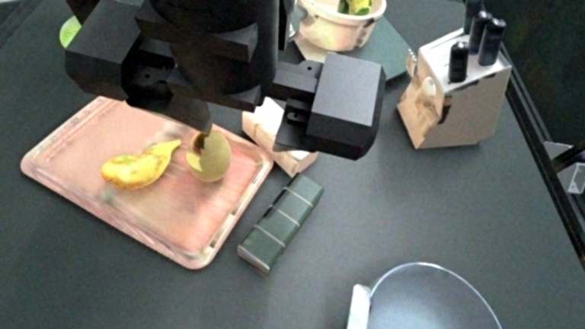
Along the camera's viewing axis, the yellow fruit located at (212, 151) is twenty-eight centimetres out.
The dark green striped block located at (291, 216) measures four centimetres across.
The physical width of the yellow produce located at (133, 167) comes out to three centimetres.
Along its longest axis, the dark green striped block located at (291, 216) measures ten centimetres.
